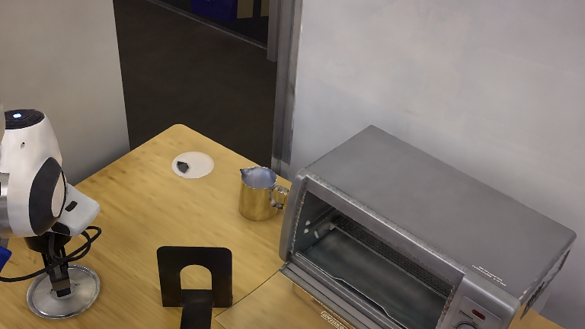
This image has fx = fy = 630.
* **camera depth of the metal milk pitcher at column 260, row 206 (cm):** 122
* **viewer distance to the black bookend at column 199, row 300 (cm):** 109
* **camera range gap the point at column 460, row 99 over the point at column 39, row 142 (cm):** 40
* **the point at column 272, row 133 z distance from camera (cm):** 272
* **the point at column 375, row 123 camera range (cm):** 139
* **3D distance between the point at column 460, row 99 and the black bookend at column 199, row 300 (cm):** 63
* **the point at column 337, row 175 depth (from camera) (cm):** 99
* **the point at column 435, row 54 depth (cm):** 122
